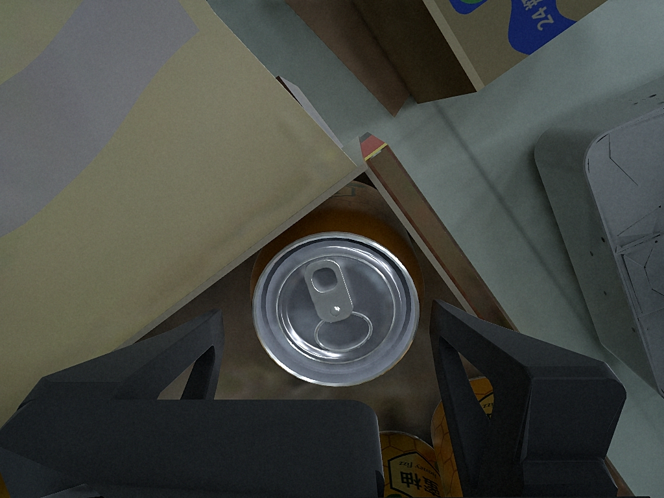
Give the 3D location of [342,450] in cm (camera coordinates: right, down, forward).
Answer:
(0.2, 3.5, 8.3)

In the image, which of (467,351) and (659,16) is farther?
(659,16)

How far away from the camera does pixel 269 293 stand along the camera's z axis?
0.167 metres

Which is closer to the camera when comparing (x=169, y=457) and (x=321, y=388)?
(x=169, y=457)

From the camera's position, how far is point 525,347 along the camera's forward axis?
11.2cm

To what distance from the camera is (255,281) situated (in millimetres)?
173

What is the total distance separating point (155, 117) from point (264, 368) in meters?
0.178

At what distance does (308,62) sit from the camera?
91.0cm

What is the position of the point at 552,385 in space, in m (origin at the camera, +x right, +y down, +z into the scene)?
(0.044, 0.027, 0.096)

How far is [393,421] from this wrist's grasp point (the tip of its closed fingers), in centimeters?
13.9

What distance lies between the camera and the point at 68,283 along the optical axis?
152 mm

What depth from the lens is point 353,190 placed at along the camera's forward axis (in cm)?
20.8

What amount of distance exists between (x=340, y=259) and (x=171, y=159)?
0.061 m

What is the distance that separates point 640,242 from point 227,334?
72.9 cm

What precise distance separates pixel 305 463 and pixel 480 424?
0.081 metres

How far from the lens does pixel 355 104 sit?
3.047 ft

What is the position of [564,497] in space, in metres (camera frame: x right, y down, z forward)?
(0.036, 0.038, 0.075)

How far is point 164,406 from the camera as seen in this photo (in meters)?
0.093

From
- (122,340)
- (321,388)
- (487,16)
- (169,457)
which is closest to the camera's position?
(169,457)

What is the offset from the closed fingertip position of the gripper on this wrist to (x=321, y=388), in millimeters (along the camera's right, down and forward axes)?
(-4, 55, 105)

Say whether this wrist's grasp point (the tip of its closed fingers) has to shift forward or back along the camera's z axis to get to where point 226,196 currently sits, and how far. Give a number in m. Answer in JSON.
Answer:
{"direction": "back", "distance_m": 0.033}

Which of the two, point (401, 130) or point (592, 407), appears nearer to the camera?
point (592, 407)

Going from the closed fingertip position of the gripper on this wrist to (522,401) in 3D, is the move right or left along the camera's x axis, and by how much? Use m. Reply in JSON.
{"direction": "right", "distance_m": 0.041}

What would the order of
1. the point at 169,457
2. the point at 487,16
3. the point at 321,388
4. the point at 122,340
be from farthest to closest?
1. the point at 487,16
2. the point at 321,388
3. the point at 122,340
4. the point at 169,457

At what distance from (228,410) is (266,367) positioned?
19.0 centimetres

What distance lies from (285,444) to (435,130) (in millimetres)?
919

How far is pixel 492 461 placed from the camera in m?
0.116
